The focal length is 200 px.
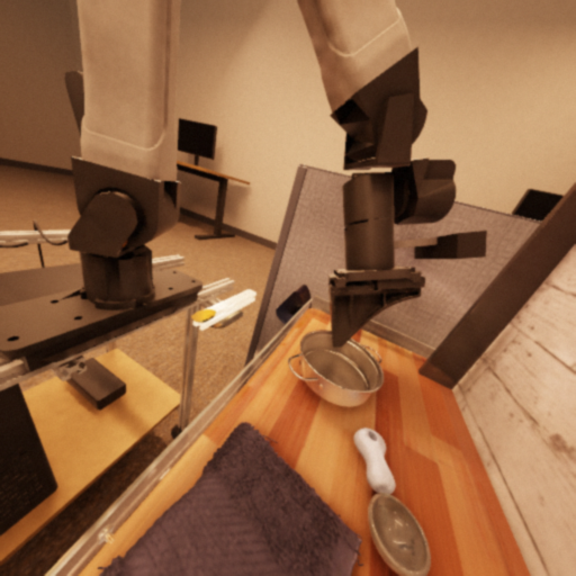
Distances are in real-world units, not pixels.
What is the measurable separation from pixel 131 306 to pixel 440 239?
0.353m

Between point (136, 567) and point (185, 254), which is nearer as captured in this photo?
point (136, 567)

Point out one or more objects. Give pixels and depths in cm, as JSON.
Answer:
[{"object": "silver metal pot", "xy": [359, 369], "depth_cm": 26.0}]

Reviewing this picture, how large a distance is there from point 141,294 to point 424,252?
1.151 feet

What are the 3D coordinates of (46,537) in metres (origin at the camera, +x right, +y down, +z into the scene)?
(-0.464, 0.480, 0.391)

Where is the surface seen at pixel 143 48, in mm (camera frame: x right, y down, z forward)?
(-105, -173, 147)

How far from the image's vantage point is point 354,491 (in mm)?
152

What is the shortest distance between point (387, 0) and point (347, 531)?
37.3 centimetres

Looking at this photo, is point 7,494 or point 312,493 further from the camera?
point 7,494

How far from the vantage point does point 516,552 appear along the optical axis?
14.4cm

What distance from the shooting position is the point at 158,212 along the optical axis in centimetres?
18.6

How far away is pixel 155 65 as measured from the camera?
15.3 cm

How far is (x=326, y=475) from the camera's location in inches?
6.16

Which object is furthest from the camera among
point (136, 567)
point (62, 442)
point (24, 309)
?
point (62, 442)

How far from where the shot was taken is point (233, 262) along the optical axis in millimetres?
1960

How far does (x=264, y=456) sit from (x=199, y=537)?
5.1 cm

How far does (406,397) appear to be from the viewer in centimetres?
25.1

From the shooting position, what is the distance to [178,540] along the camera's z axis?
0.105 meters
